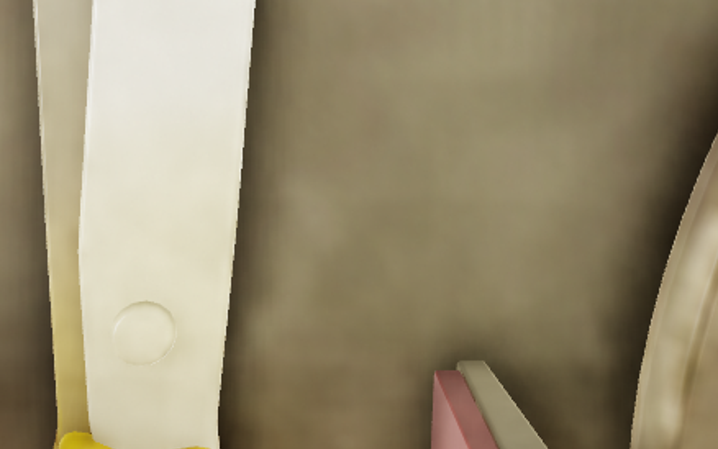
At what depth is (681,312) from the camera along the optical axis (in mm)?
163

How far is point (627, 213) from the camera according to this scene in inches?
7.31

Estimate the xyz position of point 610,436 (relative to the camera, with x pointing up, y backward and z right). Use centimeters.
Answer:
(-2.7, -19.2, 3.2)

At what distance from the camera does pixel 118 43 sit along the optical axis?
6.63 inches

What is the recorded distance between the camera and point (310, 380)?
0.613 feet

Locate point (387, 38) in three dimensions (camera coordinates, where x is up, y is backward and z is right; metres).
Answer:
(0.022, -0.178, 0.003)

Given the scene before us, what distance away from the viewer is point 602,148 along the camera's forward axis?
184 millimetres

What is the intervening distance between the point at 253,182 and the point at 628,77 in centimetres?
4.7

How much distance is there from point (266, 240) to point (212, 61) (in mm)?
25

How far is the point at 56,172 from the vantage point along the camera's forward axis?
0.567ft

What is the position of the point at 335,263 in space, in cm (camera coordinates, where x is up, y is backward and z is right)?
(-0.5, -18.4, -0.3)

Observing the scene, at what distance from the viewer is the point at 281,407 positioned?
0.187 meters

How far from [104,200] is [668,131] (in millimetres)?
68

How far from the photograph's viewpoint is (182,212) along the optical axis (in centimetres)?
17.2

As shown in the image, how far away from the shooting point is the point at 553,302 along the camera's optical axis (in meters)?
0.187
